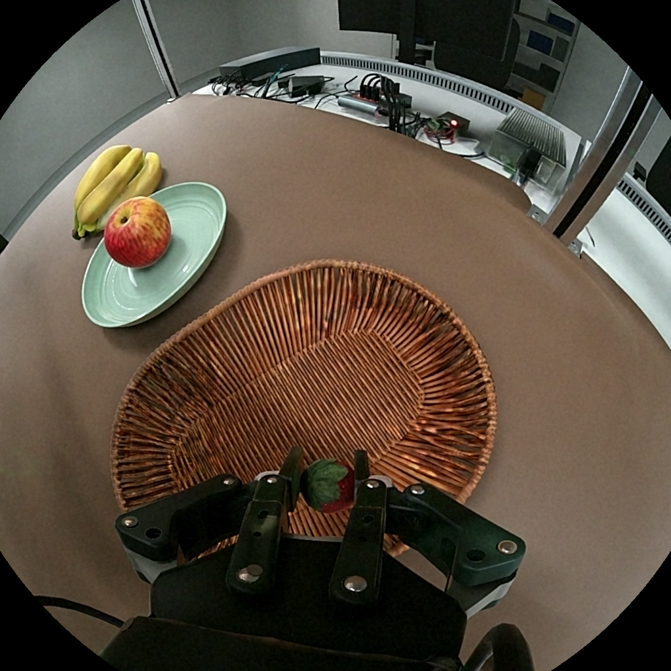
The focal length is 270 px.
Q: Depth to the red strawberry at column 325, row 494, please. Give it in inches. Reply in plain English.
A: Somewhere near 4.6 inches.
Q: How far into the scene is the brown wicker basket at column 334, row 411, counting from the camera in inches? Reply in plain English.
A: I'd estimate 7.1 inches.
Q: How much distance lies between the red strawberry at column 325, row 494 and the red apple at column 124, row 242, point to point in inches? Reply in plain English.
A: approx 10.2 inches
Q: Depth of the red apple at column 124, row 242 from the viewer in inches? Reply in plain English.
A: I'd say 7.5 inches.
